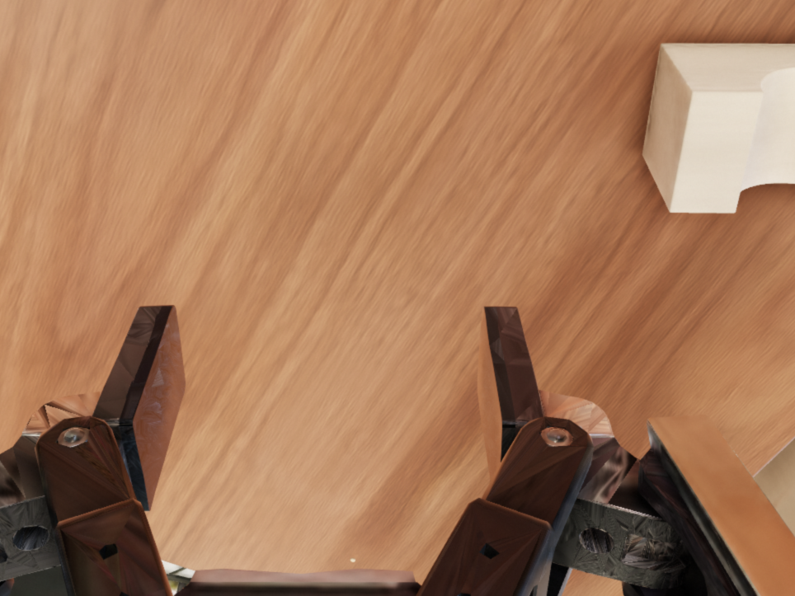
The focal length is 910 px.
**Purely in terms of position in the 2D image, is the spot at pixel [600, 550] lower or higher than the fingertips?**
The spot at pixel [600, 550] is lower in the 2D image.

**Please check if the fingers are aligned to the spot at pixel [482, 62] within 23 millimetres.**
no

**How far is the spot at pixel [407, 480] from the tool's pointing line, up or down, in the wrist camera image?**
Move 100 millimetres down.

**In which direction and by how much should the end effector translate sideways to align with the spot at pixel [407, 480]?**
Estimate: 19 millimetres right.

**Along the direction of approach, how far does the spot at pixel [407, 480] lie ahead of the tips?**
That'd be 62 millimetres.

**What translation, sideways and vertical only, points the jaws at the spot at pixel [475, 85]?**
Go 33 millimetres right and 35 millimetres up.

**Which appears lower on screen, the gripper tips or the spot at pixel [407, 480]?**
The spot at pixel [407, 480] is lower in the photo.

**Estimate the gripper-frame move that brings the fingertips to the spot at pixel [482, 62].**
Go 35 millimetres right, 41 millimetres up and 54 millimetres forward.

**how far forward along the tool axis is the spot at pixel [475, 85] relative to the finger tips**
54 millimetres in the pointing direction.

